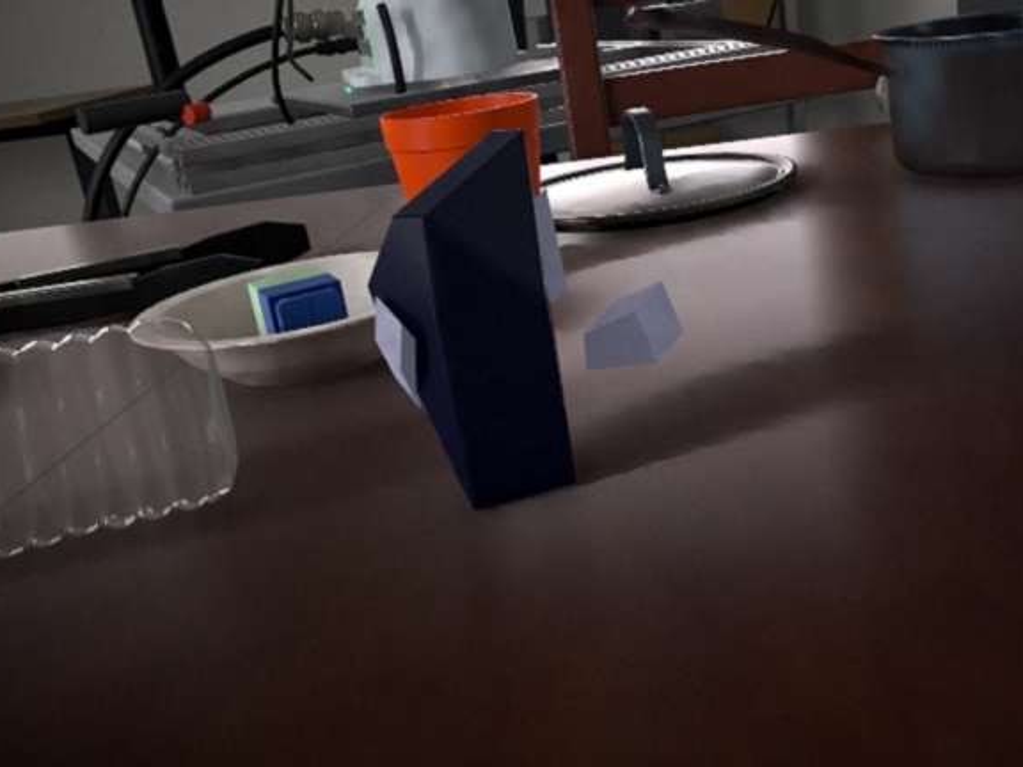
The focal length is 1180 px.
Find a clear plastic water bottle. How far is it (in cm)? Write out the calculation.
Pixel: (80, 398)
Endpoints: (73, 333), (114, 529)
Size in pixels = √((114 - 73)² + (529 - 333)²) = 200 px
Physical size ≈ 6.0 cm
Depth = focal length × physical size / size in pixels = 1180 × 6.0 / 200 = 35.4 cm
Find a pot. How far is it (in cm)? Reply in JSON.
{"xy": [967, 102], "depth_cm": 67.1}
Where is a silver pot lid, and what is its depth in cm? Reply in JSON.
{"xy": [647, 196], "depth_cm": 71.1}
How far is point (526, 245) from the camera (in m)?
0.341
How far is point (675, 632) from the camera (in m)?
0.275
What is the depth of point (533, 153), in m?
0.588
